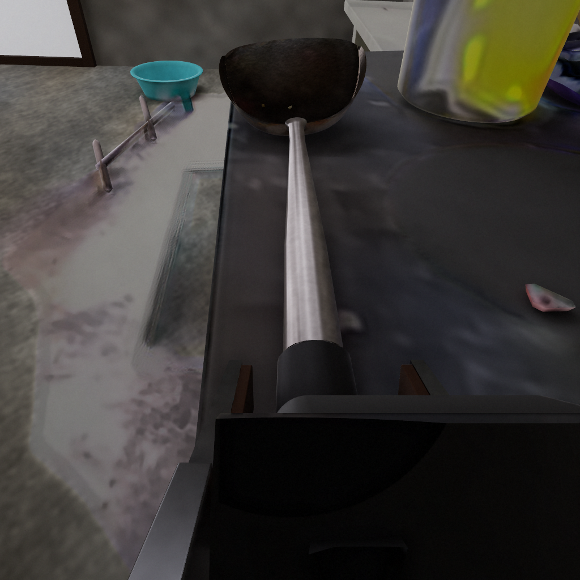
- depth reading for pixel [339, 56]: 30.8 cm
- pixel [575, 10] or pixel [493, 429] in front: pixel [493, 429]
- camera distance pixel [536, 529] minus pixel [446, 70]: -27.2 cm
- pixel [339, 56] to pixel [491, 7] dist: 10.2 cm
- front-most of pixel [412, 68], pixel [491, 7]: pixel [491, 7]
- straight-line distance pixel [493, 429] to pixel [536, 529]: 0.4 cm
